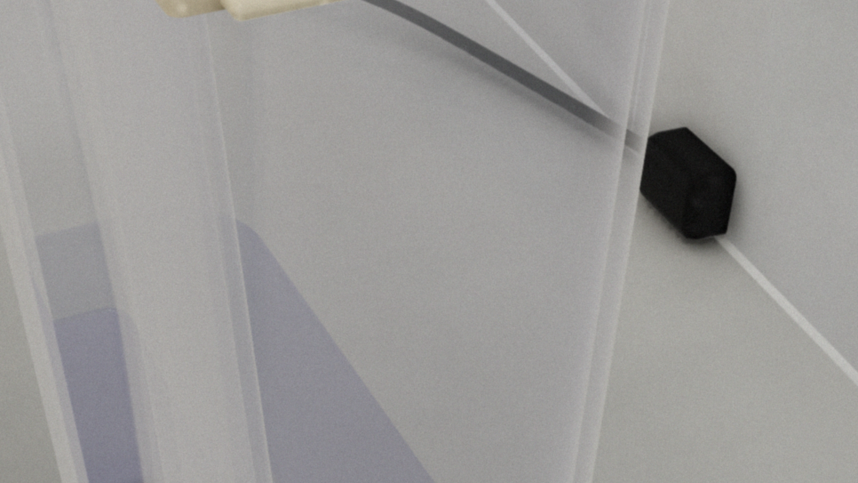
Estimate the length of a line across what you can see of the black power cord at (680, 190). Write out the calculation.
Real span ≈ 3.0 cm
Edge pixels: (659, 212), (717, 154)
Span in the image = √((717 - 659)² + (212 - 154)²) = 82 px
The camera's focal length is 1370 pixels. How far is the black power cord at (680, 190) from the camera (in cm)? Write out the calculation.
Distance from the camera = focal length × real span / span in the image = 1370 × 3.0 / 82 = 50.1 cm
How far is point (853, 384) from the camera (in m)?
0.440
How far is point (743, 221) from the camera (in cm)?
48.9
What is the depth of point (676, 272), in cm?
48.9
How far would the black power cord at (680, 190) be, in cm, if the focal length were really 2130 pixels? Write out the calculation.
Distance from the camera = focal length × real span / span in the image = 2130 × 3.0 / 82 = 77.9 cm
